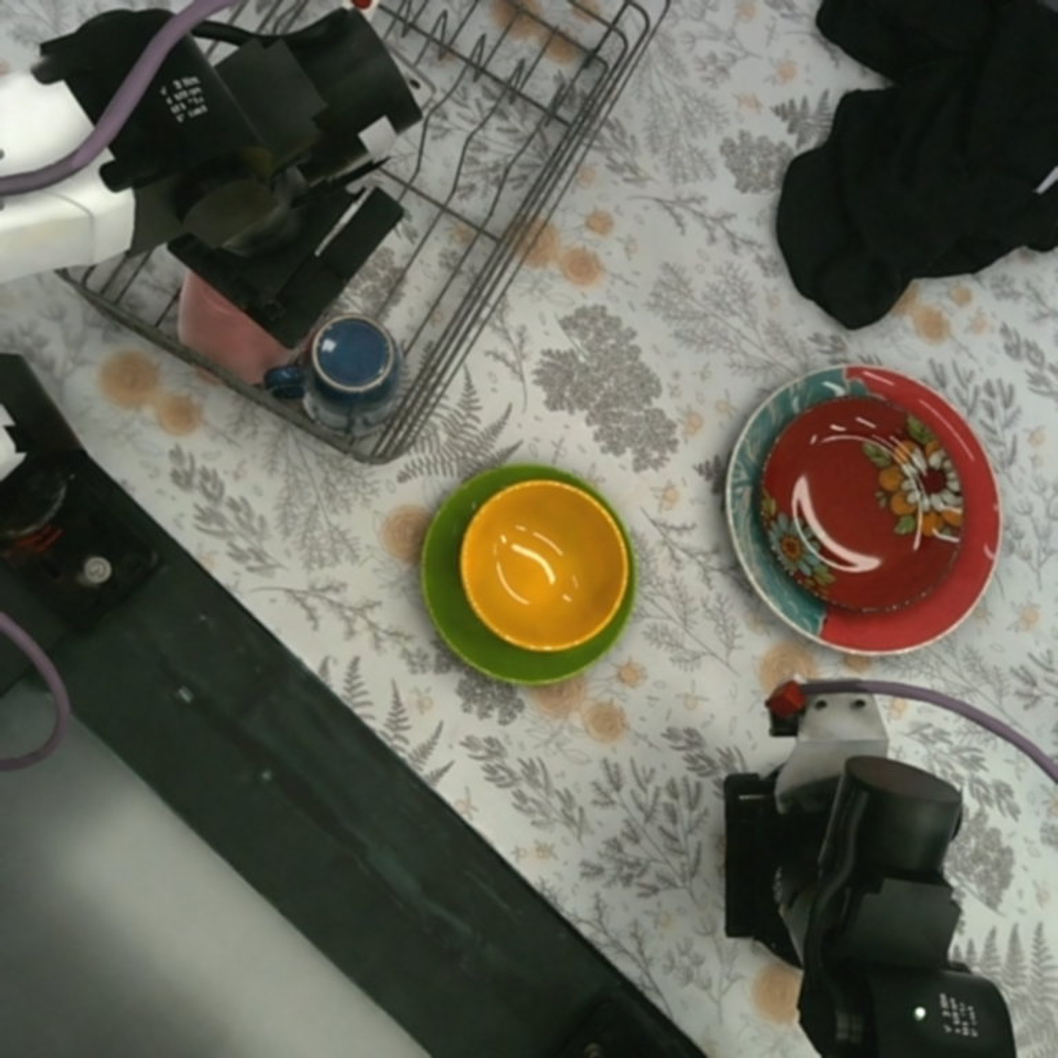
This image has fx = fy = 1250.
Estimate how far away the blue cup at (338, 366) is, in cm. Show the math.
Actual size ≈ 7.1 cm
Opposite edges: (303, 345), (396, 402)
Size in pixels = √((396 − 303)² + (402 − 345)²) = 109 px
Distance from the camera = focal length × actual size ÷ size in pixels = 1250 × 7.1 ÷ 109 = 81.4 cm
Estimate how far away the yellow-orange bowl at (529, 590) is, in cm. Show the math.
Actual size ≈ 11.1 cm
Opposite edges: (483, 505), (604, 626)
Size in pixels = √((604 − 483)² + (626 − 505)²) = 171 px
Distance from the camera = focal length × actual size ÷ size in pixels = 1250 × 11.1 ÷ 171 = 81.1 cm
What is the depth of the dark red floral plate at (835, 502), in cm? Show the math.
Actual size ≈ 16.1 cm
Opposite edges: (861, 395), (861, 613)
Size in pixels = 613 − 395 = 218 px
Distance from the camera = focal length × actual size ÷ size in pixels = 1250 × 16.1 ÷ 218 = 92.3 cm
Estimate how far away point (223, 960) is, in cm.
80.0
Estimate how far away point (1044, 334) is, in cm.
99.8
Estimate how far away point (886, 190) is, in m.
0.94
